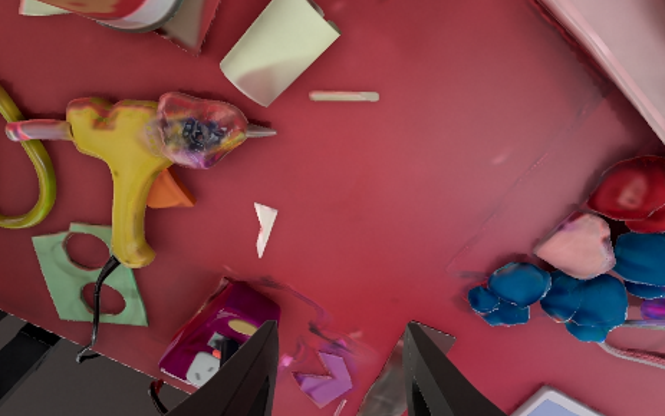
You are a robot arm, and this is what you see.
What's the depth of the white paper scrap at x=264, y=233 in this frame, in cm? Just the number. 26.1
From where the camera stands, is the purple paper scrap at x=318, y=389 or the yellow glue gun at x=190, y=129 closer? yellow glue gun
The yellow paper roll at x=267, y=46 or pixel x=88, y=141, which one's closer? yellow paper roll at x=267, y=46
What is the depth value of pixel x=523, y=277, in cm? Just the number. 25.1
need distance the green paper scrap at x=65, y=276 to the yellow glue gun at x=190, y=129
(in cm) Just the number. 17.6
depth of the green paper scrap at x=65, y=276
(in cm) Just the number. 28.2
